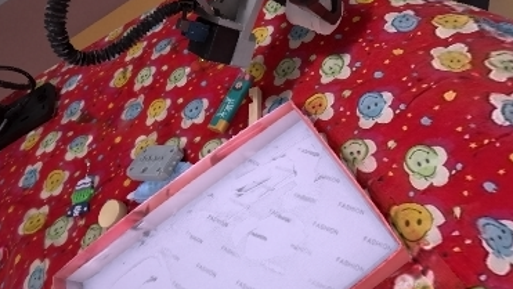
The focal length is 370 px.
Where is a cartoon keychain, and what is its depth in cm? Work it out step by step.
Position in the image: (80, 198)
Edge pixels: (77, 215), (87, 177)
Size in pixels = √((87 - 77)² + (215 - 177)²) = 39 px
Actual size ≈ 4.7 cm
Distance = focal length × actual size / size in pixels = 370 × 4.7 / 39 = 44.6 cm
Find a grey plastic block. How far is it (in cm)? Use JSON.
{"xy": [162, 158], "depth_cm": 40.8}
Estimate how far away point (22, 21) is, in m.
1.67
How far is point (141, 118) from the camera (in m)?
0.49
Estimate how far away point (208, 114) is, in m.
0.45
